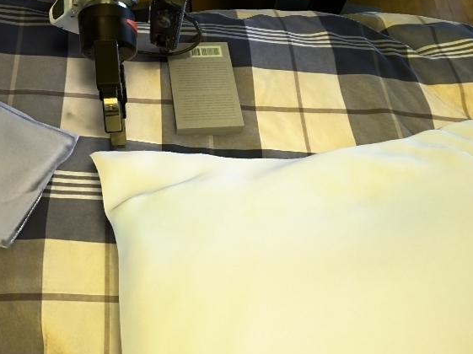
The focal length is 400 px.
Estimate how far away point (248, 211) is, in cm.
48.7
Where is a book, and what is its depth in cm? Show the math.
Position in the image: (205, 94)
Endpoints: (171, 94), (236, 86)
Size in pixels = √((236 - 171)² + (94 - 86)²) = 65 px
Real size ≈ 10.6 cm
Depth = focal length · real size / size in pixels = 400 · 10.6 / 65 = 65.2 cm
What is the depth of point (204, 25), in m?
0.70
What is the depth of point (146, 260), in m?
0.45
